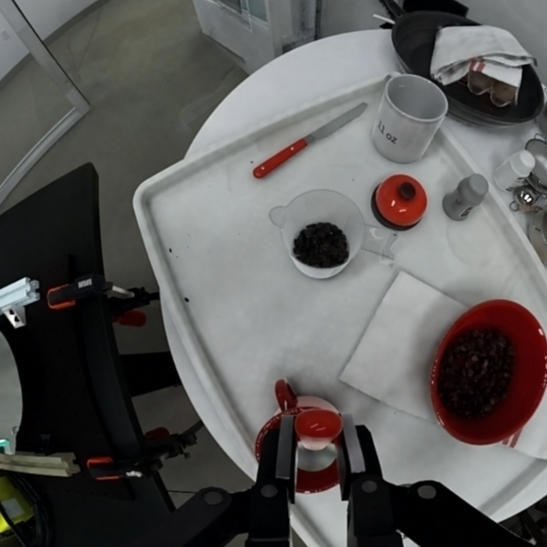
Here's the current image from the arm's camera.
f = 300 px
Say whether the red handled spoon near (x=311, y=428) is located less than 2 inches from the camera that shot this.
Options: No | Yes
No
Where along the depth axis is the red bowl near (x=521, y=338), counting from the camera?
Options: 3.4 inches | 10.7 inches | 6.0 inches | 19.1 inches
10.7 inches
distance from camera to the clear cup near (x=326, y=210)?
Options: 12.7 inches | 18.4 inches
12.7 inches
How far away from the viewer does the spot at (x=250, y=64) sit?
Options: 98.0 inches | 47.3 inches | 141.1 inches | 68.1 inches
47.3 inches
